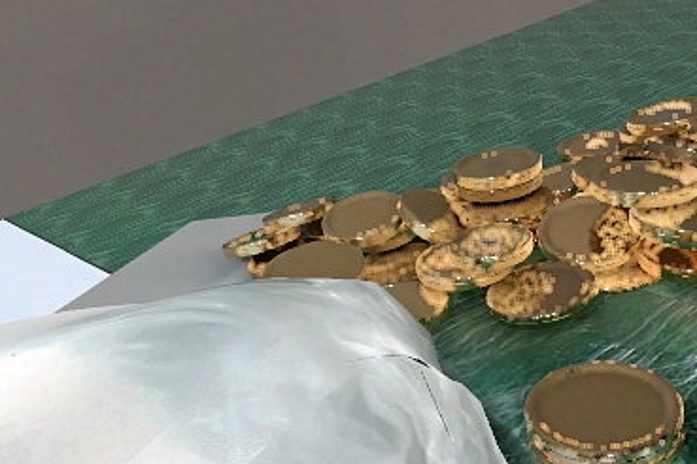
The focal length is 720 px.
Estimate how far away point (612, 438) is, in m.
0.326
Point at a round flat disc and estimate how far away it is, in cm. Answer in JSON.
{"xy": [505, 236], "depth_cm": 51.9}
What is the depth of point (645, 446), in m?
0.316
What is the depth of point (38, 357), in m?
0.374
